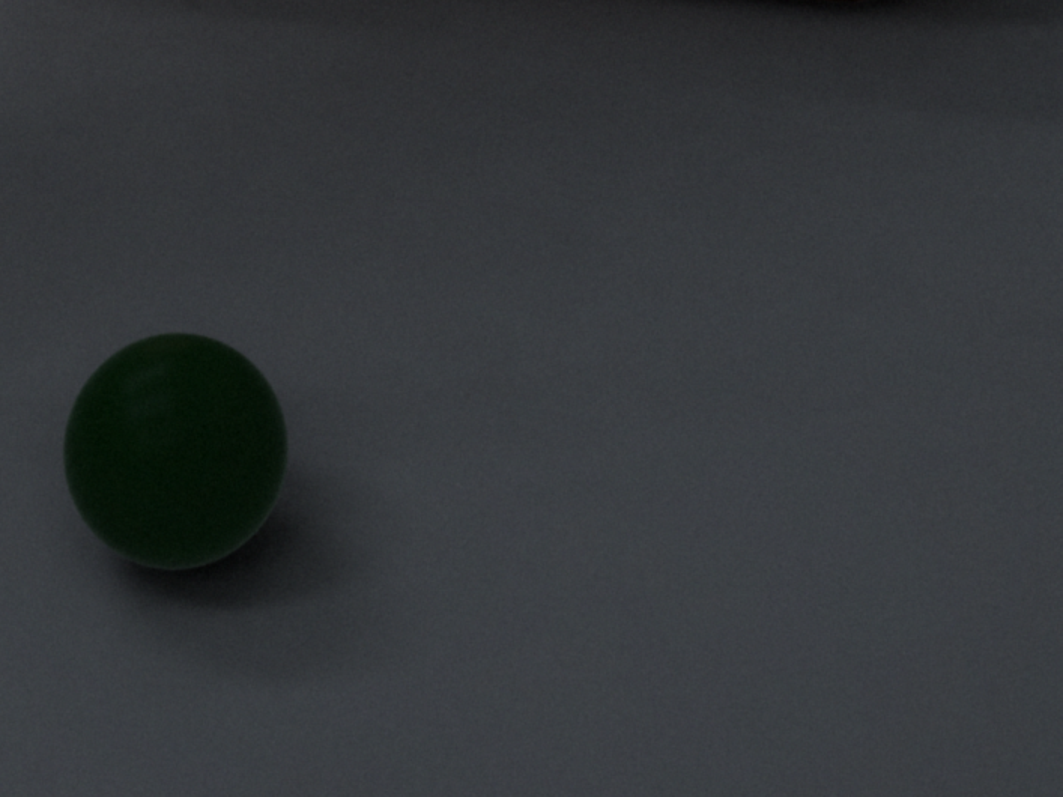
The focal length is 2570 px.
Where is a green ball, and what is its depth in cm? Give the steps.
Location: (209, 463)
Edges: (93, 533), (258, 368)
Size in the image = √((258 - 93)² + (533 - 368)²) = 233 px
Actual size ≈ 4.2 cm
Distance from the camera = focal length × actual size / size in the image = 2570 × 4.2 / 233 = 46.3 cm
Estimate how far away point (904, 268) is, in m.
0.559
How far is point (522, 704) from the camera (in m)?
0.454
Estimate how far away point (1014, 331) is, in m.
0.541
